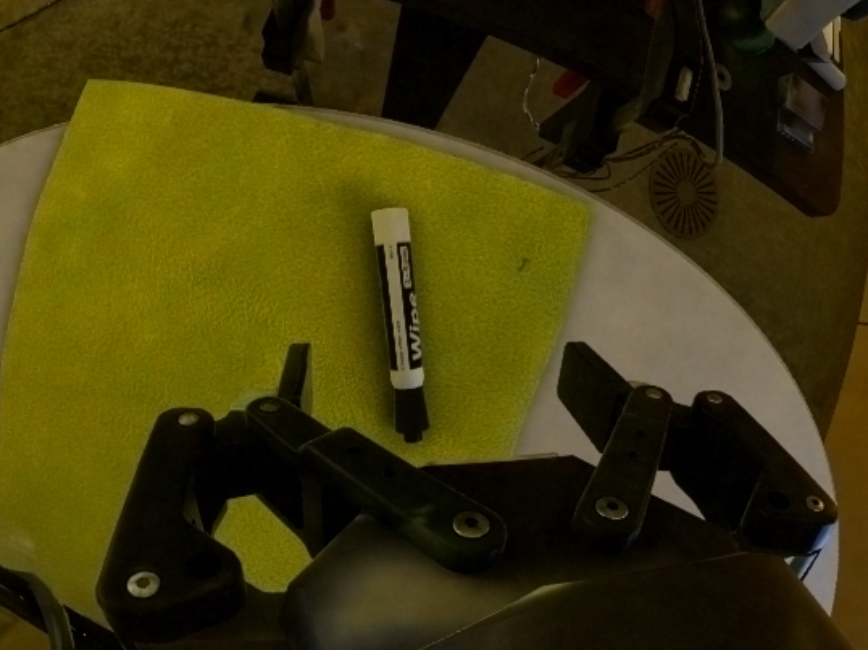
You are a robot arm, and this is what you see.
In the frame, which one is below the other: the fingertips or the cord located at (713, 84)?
the fingertips
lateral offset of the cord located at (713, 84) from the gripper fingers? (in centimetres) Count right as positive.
+18.4
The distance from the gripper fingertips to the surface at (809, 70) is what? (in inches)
15.0
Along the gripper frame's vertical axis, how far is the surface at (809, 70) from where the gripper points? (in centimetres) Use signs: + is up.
+16.2
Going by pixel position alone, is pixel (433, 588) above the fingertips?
no
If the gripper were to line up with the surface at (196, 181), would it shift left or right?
left
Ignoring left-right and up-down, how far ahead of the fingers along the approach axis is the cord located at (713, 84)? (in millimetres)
89
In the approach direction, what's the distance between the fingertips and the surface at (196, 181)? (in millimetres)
112
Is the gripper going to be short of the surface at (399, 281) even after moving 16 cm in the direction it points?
no
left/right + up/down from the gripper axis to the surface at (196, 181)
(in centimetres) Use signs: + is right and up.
(-11.3, +5.2)
